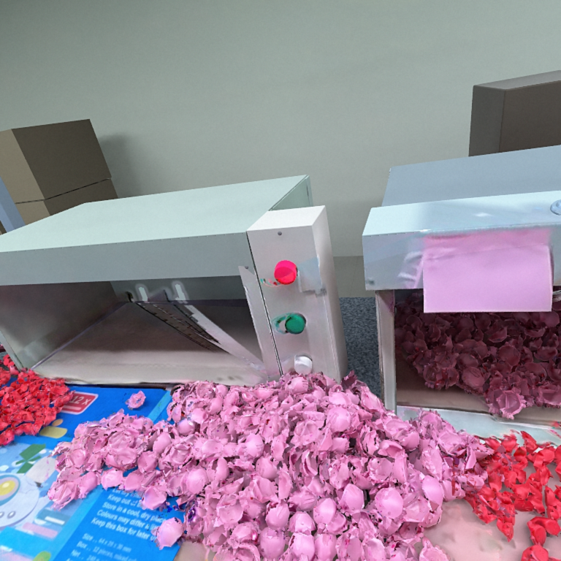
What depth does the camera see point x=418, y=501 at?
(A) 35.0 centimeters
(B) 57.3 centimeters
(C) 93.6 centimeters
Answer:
A
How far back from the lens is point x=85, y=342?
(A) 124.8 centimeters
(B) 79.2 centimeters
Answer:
B
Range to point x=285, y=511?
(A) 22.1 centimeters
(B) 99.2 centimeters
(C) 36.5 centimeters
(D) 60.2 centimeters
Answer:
C
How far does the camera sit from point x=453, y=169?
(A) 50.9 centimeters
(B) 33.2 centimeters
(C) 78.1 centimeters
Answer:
A
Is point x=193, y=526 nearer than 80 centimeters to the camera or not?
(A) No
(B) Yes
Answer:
B
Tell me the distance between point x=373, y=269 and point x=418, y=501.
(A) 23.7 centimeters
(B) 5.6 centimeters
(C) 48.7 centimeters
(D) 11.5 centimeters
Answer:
A
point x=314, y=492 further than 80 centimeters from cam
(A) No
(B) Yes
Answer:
A
